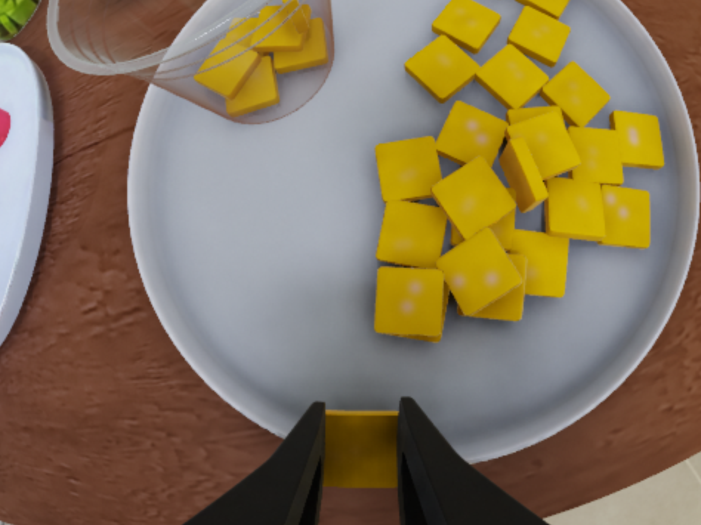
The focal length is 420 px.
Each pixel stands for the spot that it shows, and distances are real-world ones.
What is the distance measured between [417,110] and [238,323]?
0.109m

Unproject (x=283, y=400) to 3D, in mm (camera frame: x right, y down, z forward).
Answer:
(-26, 53, 154)

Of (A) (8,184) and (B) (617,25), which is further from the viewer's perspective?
(A) (8,184)

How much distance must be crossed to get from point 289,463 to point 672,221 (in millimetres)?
159

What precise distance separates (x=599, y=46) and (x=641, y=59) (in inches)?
0.78

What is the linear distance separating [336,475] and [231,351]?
0.072m

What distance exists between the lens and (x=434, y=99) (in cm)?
15.4

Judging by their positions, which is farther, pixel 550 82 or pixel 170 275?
pixel 170 275

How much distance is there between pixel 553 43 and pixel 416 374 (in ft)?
0.471

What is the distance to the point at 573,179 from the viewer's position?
13.8cm

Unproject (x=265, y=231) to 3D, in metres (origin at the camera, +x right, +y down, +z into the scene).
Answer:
(-0.033, -0.012, 0.161)

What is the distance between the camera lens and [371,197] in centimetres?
15.5

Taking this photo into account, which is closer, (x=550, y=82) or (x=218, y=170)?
(x=550, y=82)

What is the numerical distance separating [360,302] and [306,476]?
0.084 m

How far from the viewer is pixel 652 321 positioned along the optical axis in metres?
0.123

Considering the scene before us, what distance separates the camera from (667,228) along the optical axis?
0.133 metres

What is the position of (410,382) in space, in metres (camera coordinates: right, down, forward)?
(0.022, 0.044, 0.148)

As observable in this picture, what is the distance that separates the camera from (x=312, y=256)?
0.157 metres

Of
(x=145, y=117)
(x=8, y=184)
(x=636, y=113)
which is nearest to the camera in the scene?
(x=636, y=113)

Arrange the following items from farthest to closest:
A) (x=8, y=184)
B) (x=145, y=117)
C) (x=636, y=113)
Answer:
(x=8, y=184) → (x=145, y=117) → (x=636, y=113)

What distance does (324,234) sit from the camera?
0.516ft

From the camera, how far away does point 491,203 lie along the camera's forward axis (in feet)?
0.450

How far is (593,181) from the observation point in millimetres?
137
